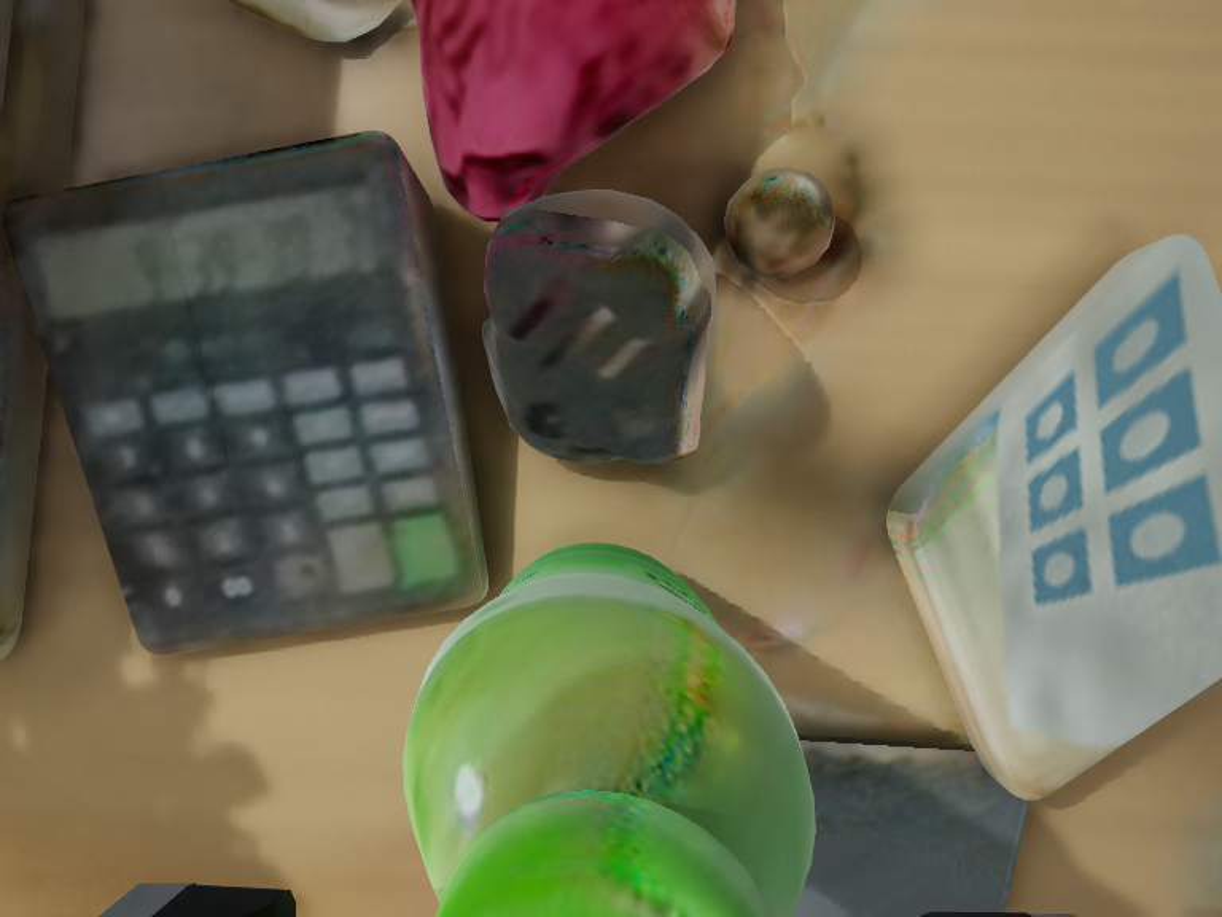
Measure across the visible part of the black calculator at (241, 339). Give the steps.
Physical size ≈ 15.3 cm
Endpoints: (207, 160), (298, 635)
Size in pixels = √((298 − 207)² + (635 − 160)²) = 484 px
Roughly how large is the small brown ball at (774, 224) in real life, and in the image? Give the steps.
Physical size ≈ 3.7 cm
Endpoints: (730, 249), (829, 194)
Size in pixels = √((829 − 730)² + (249 − 194)²) = 113 px
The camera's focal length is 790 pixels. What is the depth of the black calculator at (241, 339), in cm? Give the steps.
Distance = focal length × physical size / size in pixels = 790 × 15.3 / 484 = 25.0 cm
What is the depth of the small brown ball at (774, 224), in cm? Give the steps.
Distance = focal length × physical size / size in pixels = 790 × 3.7 / 113 = 25.9 cm
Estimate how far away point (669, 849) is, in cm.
7.6
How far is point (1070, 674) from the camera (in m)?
0.241
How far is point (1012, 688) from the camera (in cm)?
24.2
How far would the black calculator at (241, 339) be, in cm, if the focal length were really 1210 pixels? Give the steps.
Distance = focal length × physical size / size in pixels = 1210 × 15.3 / 484 = 38.2 cm
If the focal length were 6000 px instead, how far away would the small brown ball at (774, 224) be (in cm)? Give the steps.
Distance = focal length × physical size / size in pixels = 6000 × 3.7 / 113 = 196.5 cm
